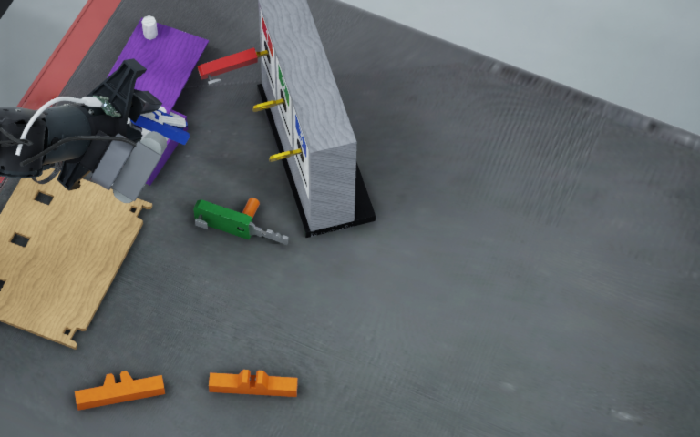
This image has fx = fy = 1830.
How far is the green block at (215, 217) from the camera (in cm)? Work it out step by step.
True span: about 6.7 cm
Opposite edges: (194, 211), (248, 228)
Span in pixels = sqrt((248 - 194)^2 + (228 - 211)^2) = 57 px
Depth = focal length * true span / span in pixels = 1830 * 6.7 / 57 = 215.1 cm
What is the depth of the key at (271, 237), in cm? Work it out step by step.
True span: about 4.8 cm
Opposite edges: (248, 228), (287, 243)
Span in pixels = sqrt((287 - 248)^2 + (243 - 228)^2) = 42 px
Depth = focal length * true span / span in pixels = 1830 * 4.8 / 42 = 209.1 cm
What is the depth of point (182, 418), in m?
1.996
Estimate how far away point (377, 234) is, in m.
2.120
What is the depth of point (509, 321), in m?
2.063
